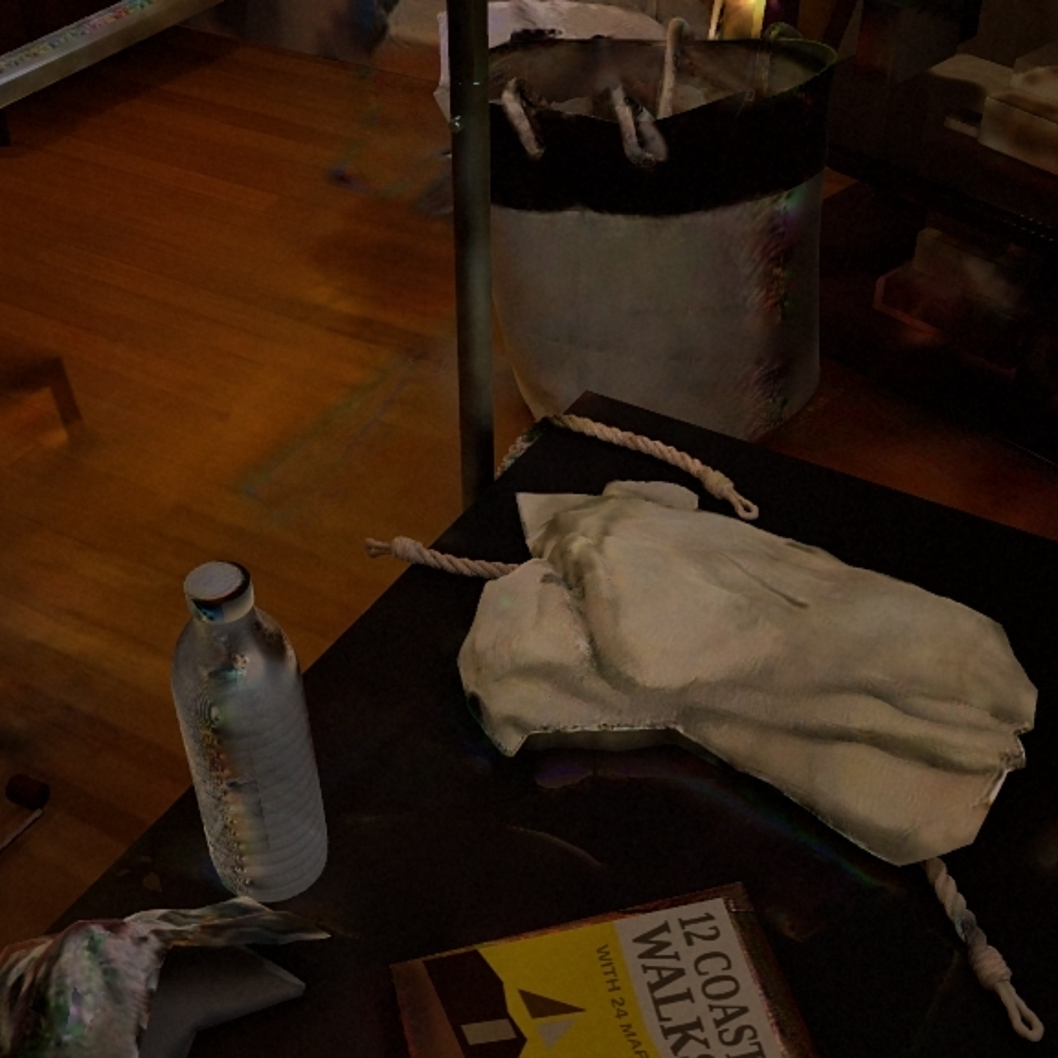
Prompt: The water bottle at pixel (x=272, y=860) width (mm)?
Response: 61

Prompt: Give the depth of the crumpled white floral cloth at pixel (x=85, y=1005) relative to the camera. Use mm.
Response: 664

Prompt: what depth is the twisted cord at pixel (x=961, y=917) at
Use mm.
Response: 758

